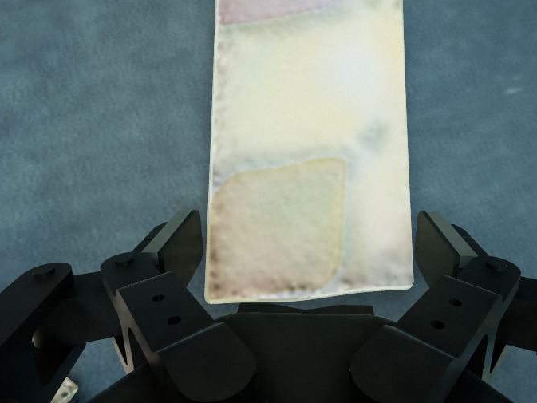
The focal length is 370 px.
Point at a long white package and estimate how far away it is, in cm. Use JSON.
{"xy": [312, 8], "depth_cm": 16.2}
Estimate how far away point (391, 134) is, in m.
0.15
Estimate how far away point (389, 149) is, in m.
0.15
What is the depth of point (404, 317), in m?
0.07
